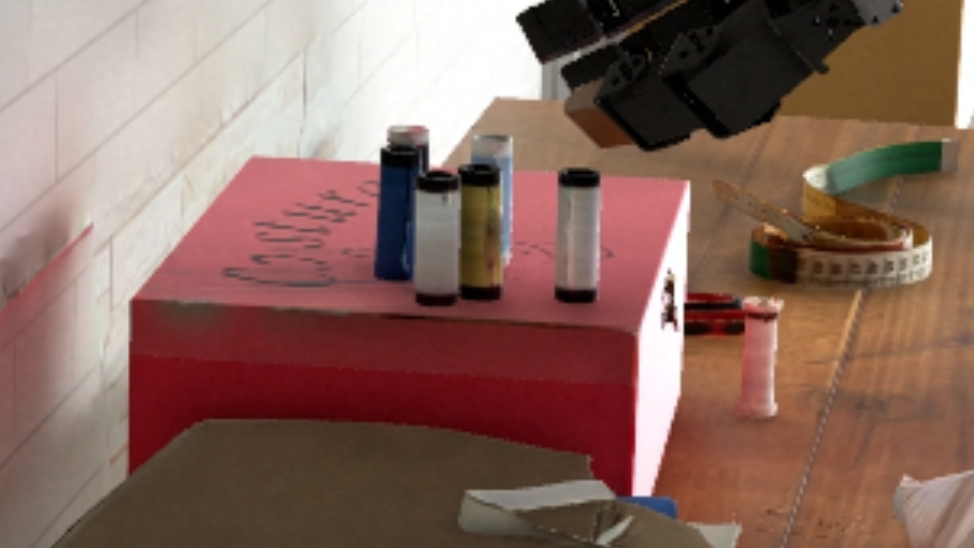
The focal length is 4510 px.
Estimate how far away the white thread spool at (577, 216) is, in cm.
193.8
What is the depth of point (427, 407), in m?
1.893
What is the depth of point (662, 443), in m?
2.081
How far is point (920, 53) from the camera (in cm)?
389.9
